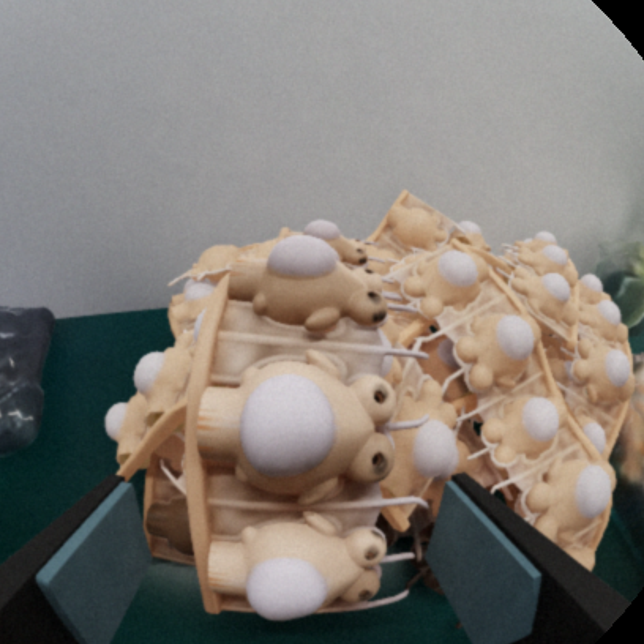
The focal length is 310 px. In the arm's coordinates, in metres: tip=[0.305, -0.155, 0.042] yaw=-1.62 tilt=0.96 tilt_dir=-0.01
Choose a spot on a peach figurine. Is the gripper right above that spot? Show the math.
Peach figurine: at (289, 289)
Spot straight below the gripper: (290, 548)
Error right in the picture ≈ 0.003 m
Error up in the picture ≈ 0.047 m
Picture right, in the arm's axes = (cos(yaw), sin(yaw)) = (cos(-1.62), sin(-1.62)) = (-0.049, -0.999)
Picture up, in the arm's axes = (-sin(yaw), cos(yaw)) = (0.999, -0.049)
Move = error right * picture right + error up * picture up = 0.003 * (-0.049, -0.999) + 0.047 * (0.999, -0.049) = (0.047, -0.005) m
Target = tip + move = (0.305, -0.155) + (0.047, -0.005) = (0.352, -0.160) m
Distance to move = sqrt(0.047^2 + (-0.005)^2) = 0.047 m
Lined up (within 0.02 m)? 0.047 >= 0.02, so no
